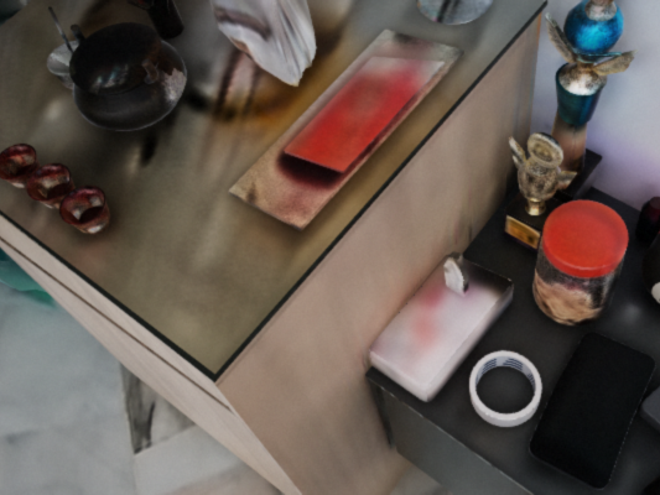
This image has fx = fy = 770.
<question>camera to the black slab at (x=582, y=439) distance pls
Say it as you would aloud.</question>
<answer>Nine hundred fifty-eight millimetres</answer>
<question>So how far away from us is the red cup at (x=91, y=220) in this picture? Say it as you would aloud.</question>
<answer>Eight hundred four millimetres</answer>
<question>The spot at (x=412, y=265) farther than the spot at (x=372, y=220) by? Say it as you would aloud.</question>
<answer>One hundred sixty-three millimetres</answer>
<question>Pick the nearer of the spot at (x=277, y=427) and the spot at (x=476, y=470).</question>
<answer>The spot at (x=277, y=427)</answer>
